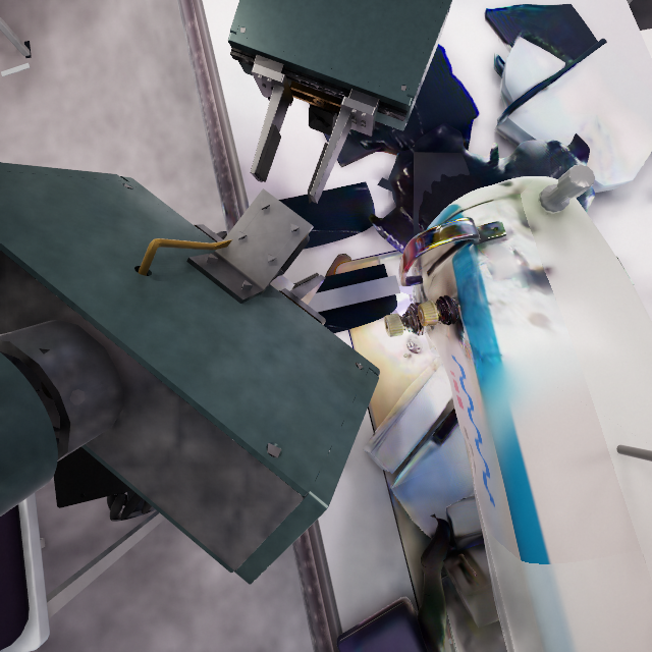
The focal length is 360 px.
Tell me the distance between the camera and the black fabric panel at 360,311.
A. 0.28 m B. 0.42 m
Answer:
B
Along the viewing direction, how far away is the point at 265,382?
A. 0.20 m B. 0.11 m C. 0.06 m
Answer:
B
How far away does the point at 567,479 sit from the point where this was shot?
A. 0.19 m B. 0.05 m C. 0.36 m D. 0.10 m
Answer:
A
I'm wondering how far the point at 600,594 is from the black fabric panel at 360,311.
A. 0.30 m B. 0.19 m
Answer:
A
At what distance from the camera does the point at 348,59 appear?
A. 0.27 m B. 0.17 m
Answer:
A
Tell me how far into the scene the point at 553,524 sits, measured from the camera.
A. 0.09 m B. 0.18 m C. 0.13 m
Answer:
B
